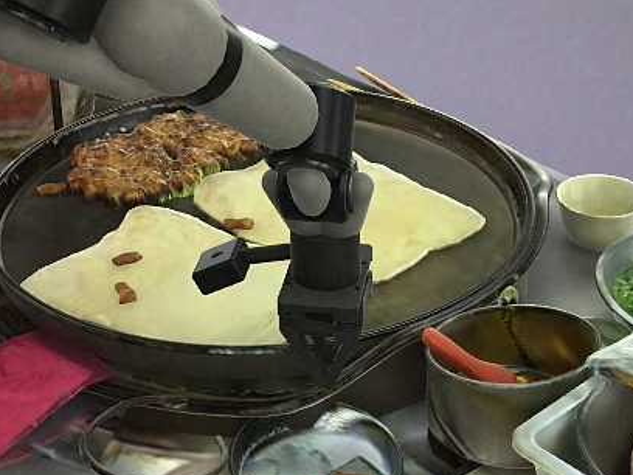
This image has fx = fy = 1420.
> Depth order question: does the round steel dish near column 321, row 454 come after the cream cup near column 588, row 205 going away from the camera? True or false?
False.
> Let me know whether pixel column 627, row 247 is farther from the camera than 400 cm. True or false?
False.
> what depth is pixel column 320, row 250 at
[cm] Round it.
Pixel column 320, row 250 sits about 113 cm away.
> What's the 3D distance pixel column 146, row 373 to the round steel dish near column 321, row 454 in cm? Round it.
I'd say 18 cm.
